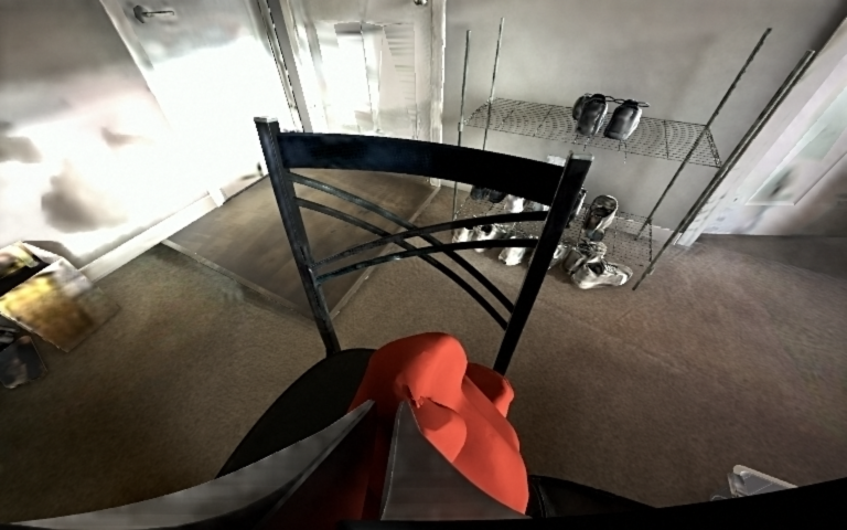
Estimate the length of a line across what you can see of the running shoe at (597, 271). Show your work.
Real span ≈ 27.2 cm
Endpoints: (573, 274), (630, 269)
Span in the image = √((630 − 573)² + (274 − 269)²) = 57 px
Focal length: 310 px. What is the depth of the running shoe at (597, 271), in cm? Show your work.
Distance from the camera = focal length × real span / span in the image = 310 × 27.2 / 57 = 147.9 cm
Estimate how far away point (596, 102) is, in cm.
109.7
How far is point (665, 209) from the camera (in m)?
1.55
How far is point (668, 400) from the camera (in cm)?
104.2
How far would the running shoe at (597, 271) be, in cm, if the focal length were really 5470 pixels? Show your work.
Distance from the camera = focal length × real span / span in the image = 5470 × 27.2 / 57 = 2610.2 cm
